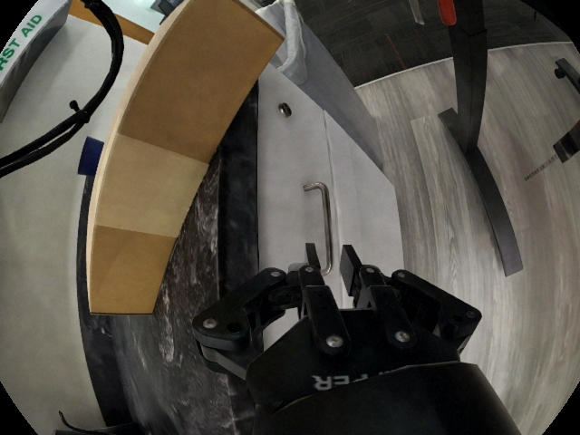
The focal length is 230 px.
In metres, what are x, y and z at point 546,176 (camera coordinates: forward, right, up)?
(0.474, 0.992, 0.160)

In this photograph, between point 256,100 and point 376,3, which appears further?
point 376,3

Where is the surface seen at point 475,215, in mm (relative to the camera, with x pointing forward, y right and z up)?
(673, 704, 9)

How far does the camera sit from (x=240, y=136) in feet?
0.61

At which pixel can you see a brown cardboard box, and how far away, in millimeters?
(184, 78), 122 millimeters

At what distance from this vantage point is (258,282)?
10.9cm

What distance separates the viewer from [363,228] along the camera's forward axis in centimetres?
42.8

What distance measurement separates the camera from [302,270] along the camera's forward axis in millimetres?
122

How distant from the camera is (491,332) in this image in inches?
21.67

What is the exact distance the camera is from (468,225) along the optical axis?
27.00 inches

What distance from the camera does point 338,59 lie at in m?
1.15

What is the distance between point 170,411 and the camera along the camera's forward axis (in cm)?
19.5

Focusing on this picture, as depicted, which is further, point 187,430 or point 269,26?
point 187,430

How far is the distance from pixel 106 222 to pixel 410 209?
3.109ft

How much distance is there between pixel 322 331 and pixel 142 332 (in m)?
0.31

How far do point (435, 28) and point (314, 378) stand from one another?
1527 millimetres

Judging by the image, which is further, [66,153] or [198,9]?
[66,153]

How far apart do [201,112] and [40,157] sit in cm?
11.2
